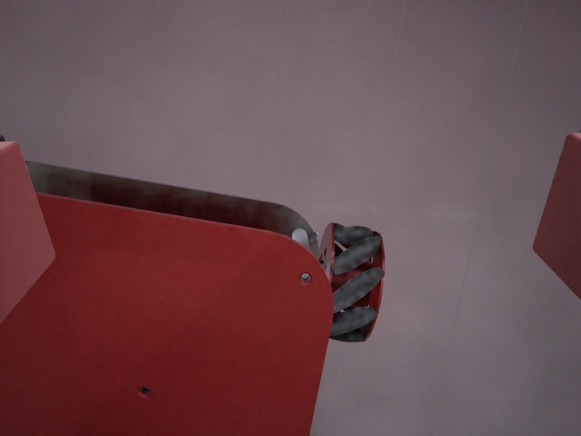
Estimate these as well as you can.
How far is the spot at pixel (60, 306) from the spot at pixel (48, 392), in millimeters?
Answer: 93 mm.
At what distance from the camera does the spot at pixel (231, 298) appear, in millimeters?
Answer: 405 mm.
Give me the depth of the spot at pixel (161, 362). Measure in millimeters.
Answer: 416 mm.
